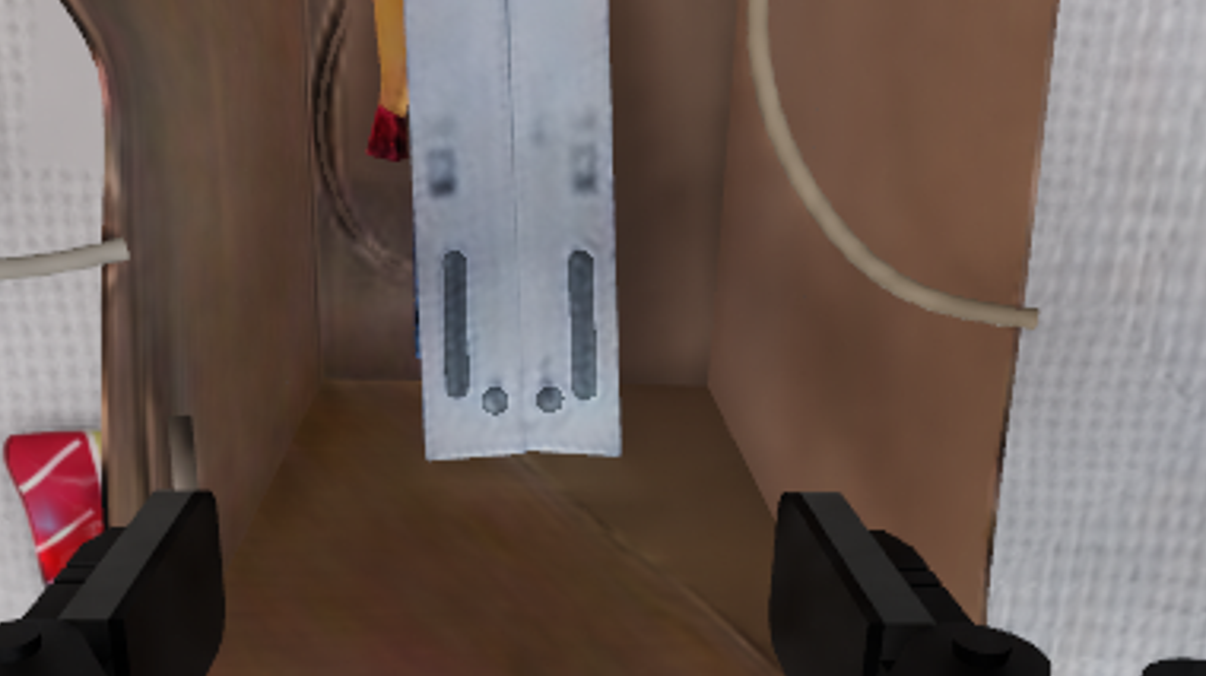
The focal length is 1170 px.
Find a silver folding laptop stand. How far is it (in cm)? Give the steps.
Pixel: (490, 58)
Opposite edges: (409, 128), (611, 121)
Apparent size = √((611 − 409)² + (128 − 121)²) = 202 px
Physical size ≈ 6.1 cm
Distance = focal length × physical size ÷ apparent size = 1170 × 6.1 ÷ 202 = 35.3 cm
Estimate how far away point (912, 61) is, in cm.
21.9
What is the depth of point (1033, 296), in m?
0.440
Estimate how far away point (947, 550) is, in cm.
20.4
